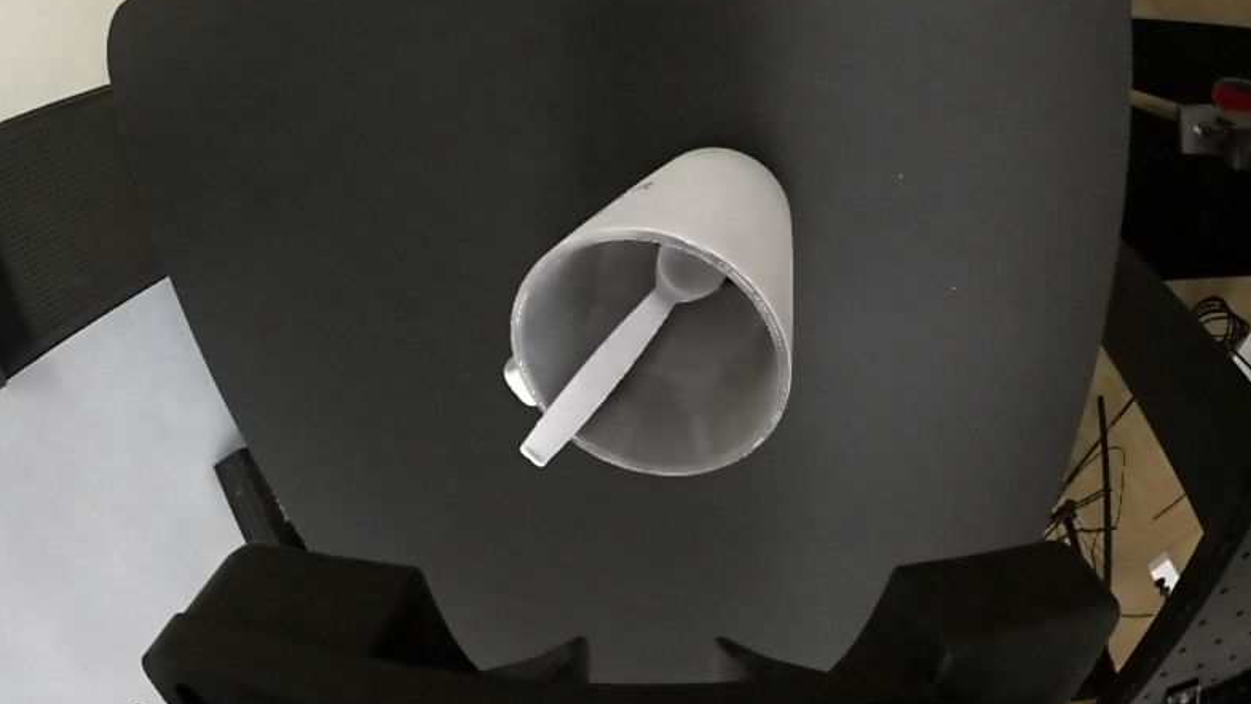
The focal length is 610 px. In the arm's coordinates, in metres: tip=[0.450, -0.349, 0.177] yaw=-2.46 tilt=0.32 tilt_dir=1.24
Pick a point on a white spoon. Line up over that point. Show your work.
White spoon: at (591, 385)
Spot straight below the gripper: (751, 307)
Error right in the image ≈ -0.041 m
Error up in the image ≈ 0.024 m (measured parallel to the ground, though from here the point appears below the landing spot)
Image right, in the arm's axes = (cos(yaw), sin(yaw)) = (cos(-2.46), sin(-2.46)) = (-0.777, -0.630)
Image up, in the arm's axes = (-sin(yaw), cos(yaw)) = (0.630, -0.777)
Move = error right * image right + error up * image up = -0.041 * (-0.777, -0.630) + 0.024 * (0.630, -0.777) = (0.047, 0.007) m
Target = tip + move = (0.450, -0.349) + (0.047, 0.007) = (0.497, -0.342) m
Distance to move = sqrt(0.047^2 + 0.007^2) = 0.048 m
Lined up before moving (within 0.02 m)? 0.048 >= 0.02, so no
